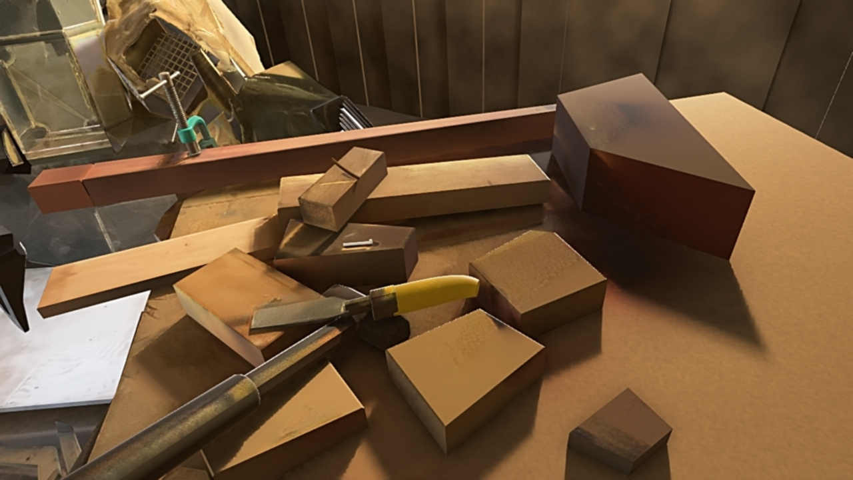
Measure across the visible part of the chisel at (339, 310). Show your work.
Real size ≈ 21.4 cm
Opposite edges: (250, 327), (479, 285)
Size in the image = √((479 - 250)² + (327 - 285)²) = 233 px
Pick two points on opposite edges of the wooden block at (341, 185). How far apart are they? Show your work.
Real size ≈ 5.6 cm
Opposite edges: (326, 172), (362, 203)
Size in the image = √((362 - 326)² + (203 - 172)²) = 48 px
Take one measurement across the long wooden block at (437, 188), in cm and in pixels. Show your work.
Real size ≈ 23.3 cm
Opposite edges: (368, 196), (547, 176)
Size in the image = √((547 - 368)² + (196 - 176)²) = 180 px
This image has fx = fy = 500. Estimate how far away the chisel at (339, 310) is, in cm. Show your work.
Distance from the camera = focal length × real size / size in the image = 500 × 21.4 / 233 = 45.9 cm
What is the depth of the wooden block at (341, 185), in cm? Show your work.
Distance from the camera = focal length × real size / size in the image = 500 × 5.6 / 48 = 58.3 cm
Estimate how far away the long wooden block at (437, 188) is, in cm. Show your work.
Distance from the camera = focal length × real size / size in the image = 500 × 23.3 / 180 = 64.7 cm
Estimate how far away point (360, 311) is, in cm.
47.0
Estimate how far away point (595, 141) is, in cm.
61.2
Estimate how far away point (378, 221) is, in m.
0.627
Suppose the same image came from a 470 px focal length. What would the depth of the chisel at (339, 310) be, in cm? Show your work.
Distance from the camera = focal length × real size / size in the image = 470 × 21.4 / 233 = 43.2 cm
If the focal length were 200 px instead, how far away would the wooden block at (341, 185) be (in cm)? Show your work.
Distance from the camera = focal length × real size / size in the image = 200 × 5.6 / 48 = 23.3 cm
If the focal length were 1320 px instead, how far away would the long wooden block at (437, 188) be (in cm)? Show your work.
Distance from the camera = focal length × real size / size in the image = 1320 × 23.3 / 180 = 170.9 cm
